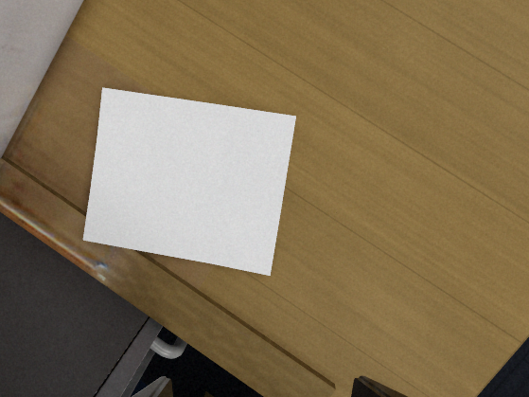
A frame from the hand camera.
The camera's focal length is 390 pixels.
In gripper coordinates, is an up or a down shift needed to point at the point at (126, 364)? down
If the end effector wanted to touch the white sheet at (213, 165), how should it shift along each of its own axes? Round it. left 2cm, down 2cm, forward 18cm
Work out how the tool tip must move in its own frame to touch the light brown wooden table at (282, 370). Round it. right 3cm, down 16cm, forward 13cm
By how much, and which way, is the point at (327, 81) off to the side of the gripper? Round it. right 5cm
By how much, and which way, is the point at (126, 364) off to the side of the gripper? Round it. left 8cm
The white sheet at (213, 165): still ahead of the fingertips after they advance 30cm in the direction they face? no
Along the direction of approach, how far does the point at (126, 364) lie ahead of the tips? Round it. 11cm
